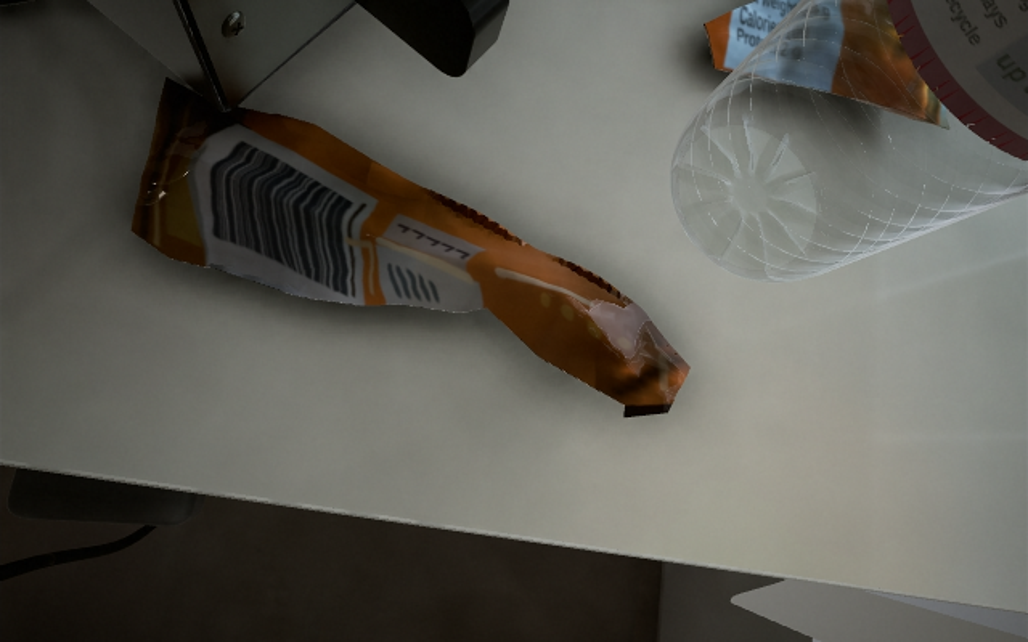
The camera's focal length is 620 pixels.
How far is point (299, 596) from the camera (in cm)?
82.1
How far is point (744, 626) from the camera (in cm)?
72.4
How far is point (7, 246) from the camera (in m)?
0.154
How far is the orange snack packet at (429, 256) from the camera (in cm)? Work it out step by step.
Physical size ≈ 13.6 cm
Endpoints: (147, 158), (666, 338)
Size in the image = sqrt((666 - 147)^2 + (338 - 158)^2) = 549 px
Depth = focal length * physical size / size in the image = 620 * 13.6 / 549 = 15.4 cm
